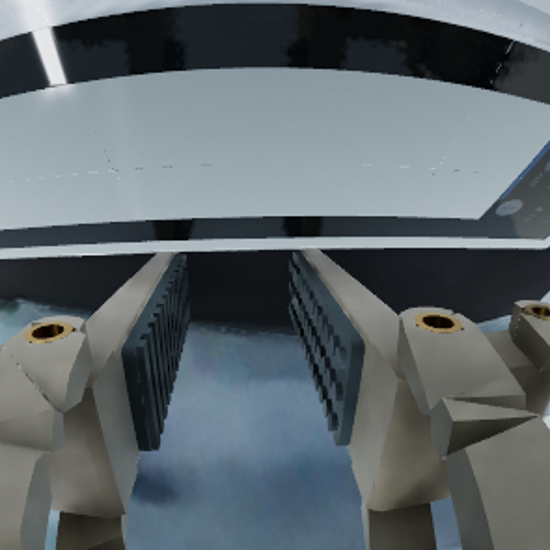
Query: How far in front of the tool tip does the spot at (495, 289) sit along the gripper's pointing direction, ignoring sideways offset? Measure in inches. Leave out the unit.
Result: 0.8
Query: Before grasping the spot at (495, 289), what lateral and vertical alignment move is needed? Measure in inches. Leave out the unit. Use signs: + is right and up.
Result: [+3.9, -0.3]
